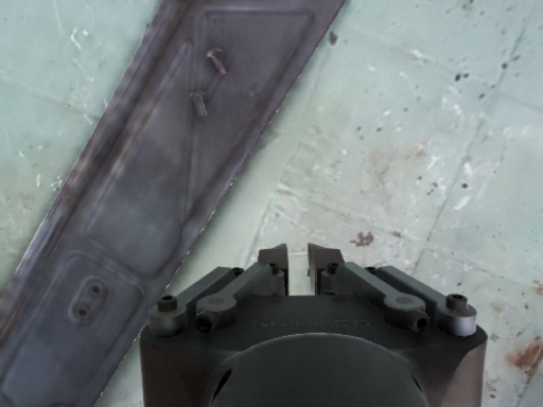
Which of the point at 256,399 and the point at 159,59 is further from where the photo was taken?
the point at 159,59

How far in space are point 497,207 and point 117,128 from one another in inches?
8.85

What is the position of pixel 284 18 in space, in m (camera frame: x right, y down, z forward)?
(0.007, -0.101, 0.248)

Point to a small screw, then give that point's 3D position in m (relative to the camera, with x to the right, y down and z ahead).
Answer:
[202,107], at (-0.038, -0.053, 0.250)

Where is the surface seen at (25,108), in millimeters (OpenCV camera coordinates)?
(-140, -54, 260)

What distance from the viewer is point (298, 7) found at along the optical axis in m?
0.246

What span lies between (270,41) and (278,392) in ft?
0.692

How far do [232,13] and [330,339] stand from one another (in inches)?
8.09

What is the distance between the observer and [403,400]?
0.079 m

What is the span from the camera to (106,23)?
0.252 meters

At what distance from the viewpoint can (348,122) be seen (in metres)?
0.260

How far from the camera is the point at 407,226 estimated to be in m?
0.268

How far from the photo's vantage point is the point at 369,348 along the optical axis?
93 mm

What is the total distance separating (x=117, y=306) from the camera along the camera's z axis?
270 millimetres

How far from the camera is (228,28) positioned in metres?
0.249

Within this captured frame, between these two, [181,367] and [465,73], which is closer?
[181,367]

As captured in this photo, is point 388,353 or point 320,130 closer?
point 388,353

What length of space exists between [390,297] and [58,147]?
21.5cm
